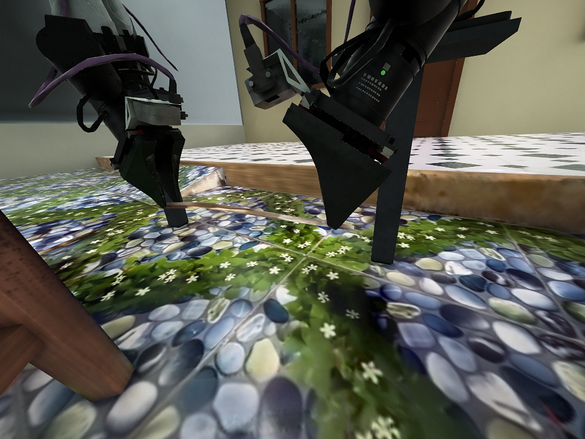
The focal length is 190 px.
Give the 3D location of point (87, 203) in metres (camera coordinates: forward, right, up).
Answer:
(0.961, -1.001, 0.082)

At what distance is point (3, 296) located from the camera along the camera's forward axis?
140 millimetres

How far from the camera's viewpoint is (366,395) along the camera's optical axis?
21.2 cm

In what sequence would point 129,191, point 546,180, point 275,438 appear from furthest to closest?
point 129,191 > point 546,180 > point 275,438

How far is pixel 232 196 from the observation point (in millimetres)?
922

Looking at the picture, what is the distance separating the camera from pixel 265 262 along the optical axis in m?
0.436

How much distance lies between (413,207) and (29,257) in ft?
2.600

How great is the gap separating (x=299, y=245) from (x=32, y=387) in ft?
1.409

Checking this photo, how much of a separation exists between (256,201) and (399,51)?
28.87 inches

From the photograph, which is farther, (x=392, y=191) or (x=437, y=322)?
(x=392, y=191)

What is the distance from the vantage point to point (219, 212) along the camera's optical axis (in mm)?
738

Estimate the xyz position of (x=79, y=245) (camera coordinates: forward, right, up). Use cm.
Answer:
(56.3, -60.3, -7.4)

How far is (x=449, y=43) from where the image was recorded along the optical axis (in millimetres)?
231

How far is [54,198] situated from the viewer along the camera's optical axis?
107.3 centimetres

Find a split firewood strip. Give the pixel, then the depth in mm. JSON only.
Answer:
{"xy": [254, 213], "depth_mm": 262}

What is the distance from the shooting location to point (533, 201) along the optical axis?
49.0cm

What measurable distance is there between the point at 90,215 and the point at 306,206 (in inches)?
34.13

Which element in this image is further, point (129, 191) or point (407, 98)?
point (129, 191)
